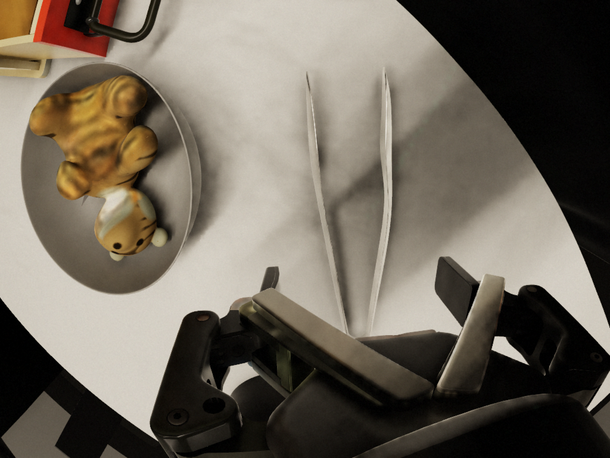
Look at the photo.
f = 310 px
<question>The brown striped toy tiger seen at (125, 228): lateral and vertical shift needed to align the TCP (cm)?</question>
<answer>left by 15.6 centimetres, up by 1.3 centimetres</answer>
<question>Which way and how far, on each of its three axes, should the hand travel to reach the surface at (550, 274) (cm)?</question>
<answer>right by 22.3 centimetres, down by 4.8 centimetres, forward by 5.8 centimetres</answer>
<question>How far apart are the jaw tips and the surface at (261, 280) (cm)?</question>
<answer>11.7 centimetres</answer>
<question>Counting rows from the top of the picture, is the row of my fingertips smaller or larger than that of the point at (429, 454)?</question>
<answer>smaller</answer>
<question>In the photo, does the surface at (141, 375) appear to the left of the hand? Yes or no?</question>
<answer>yes</answer>
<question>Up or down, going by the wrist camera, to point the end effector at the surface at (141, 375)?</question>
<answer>down</answer>
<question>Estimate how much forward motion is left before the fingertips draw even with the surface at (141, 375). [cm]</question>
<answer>9.1 centimetres</answer>
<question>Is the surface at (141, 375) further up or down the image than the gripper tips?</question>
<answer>down</answer>
